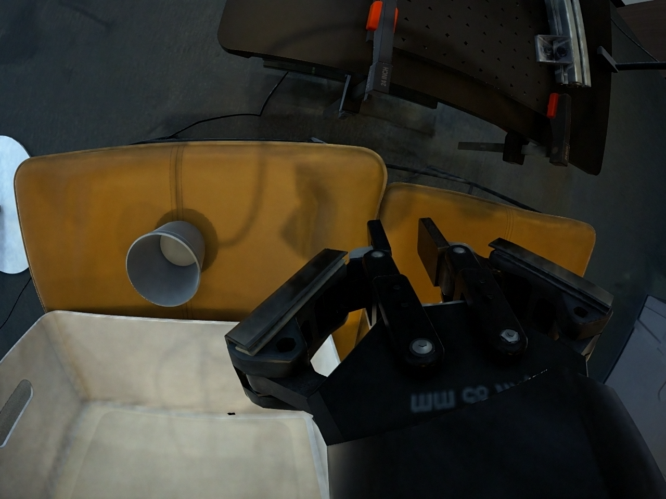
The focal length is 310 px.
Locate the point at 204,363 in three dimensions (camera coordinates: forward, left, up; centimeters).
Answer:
(35.3, 16.2, -14.4)

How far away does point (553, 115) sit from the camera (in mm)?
316

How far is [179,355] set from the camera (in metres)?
0.34

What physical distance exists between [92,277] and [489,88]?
20.88 inches

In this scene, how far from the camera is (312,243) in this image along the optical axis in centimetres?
33.1

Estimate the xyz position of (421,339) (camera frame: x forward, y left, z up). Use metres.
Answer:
(0.076, -0.023, -0.023)

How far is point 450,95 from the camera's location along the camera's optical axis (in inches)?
11.96

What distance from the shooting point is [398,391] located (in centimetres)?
6.9

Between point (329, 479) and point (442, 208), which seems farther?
point (442, 208)

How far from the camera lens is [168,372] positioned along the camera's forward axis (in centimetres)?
34.8

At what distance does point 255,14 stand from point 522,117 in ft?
1.11

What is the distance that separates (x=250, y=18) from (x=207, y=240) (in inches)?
9.51

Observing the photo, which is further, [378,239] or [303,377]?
[378,239]

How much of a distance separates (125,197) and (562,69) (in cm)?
56.7

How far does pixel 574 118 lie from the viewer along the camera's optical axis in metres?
0.34

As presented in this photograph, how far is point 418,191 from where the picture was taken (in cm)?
34.9

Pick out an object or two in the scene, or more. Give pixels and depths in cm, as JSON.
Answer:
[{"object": "grey cup", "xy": [161, 263], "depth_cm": 31.3}]

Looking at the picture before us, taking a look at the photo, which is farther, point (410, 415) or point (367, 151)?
point (367, 151)
